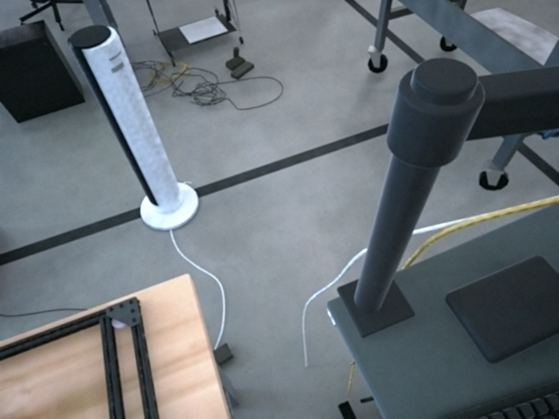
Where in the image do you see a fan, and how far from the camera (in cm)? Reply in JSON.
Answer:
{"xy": [157, 172], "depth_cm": 165.6}

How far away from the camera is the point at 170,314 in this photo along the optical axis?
29.62 inches

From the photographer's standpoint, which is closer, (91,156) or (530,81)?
(530,81)

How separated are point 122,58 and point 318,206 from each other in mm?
1079

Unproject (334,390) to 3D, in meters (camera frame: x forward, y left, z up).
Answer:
(1.384, -0.204, -0.675)

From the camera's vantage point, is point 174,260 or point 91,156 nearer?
point 174,260

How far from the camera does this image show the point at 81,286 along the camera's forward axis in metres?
1.701

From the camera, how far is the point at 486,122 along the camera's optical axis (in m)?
0.271

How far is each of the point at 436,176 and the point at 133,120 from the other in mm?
1358

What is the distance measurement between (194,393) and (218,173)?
150.7 cm

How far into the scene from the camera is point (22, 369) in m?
0.707

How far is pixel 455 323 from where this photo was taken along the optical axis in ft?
1.808

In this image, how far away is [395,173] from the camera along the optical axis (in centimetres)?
31.7

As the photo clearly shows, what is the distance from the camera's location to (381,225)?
1.250 ft

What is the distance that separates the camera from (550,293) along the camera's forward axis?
54.3cm

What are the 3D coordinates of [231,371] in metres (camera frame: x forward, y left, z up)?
(1.446, 0.188, -0.631)

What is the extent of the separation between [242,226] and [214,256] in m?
0.206

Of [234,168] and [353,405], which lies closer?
[353,405]
